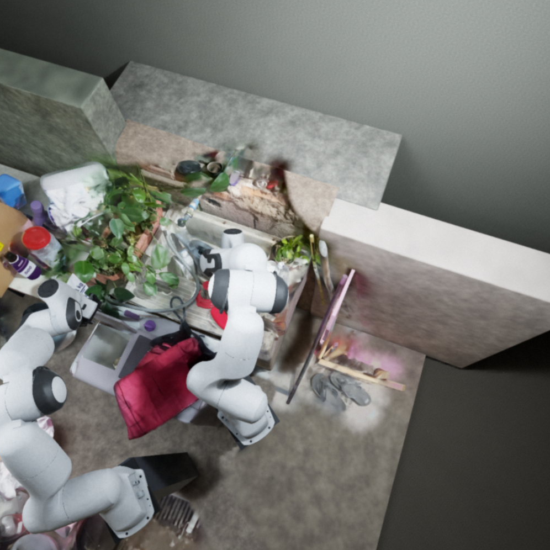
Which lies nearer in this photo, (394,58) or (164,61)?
(394,58)

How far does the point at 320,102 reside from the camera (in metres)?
1.740

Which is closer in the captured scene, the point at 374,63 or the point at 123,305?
the point at 374,63

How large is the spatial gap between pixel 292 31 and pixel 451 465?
232.1 cm

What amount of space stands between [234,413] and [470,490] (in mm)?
1815

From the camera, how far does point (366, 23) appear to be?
136.3 centimetres

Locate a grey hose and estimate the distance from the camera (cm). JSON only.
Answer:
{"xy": [176, 308], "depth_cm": 169.7}

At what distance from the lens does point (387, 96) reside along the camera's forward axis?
5.211ft

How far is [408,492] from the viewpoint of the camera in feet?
7.493

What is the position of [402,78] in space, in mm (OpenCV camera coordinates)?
(461, -710, 1493)

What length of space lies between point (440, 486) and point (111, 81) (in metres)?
2.799

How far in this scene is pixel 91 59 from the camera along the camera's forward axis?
2.039 metres

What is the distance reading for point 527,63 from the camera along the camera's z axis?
1287 millimetres

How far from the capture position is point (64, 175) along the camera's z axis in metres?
1.766

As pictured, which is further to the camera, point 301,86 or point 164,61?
point 164,61

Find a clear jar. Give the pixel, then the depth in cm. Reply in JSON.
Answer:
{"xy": [50, 260], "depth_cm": 190.6}

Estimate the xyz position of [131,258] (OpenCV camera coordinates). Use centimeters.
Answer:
(-58.0, -6.5, 167.1)

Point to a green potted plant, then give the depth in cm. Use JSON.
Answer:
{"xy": [114, 242], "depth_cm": 156.6}

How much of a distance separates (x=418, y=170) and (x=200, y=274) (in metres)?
1.138

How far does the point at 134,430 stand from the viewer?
1598 millimetres
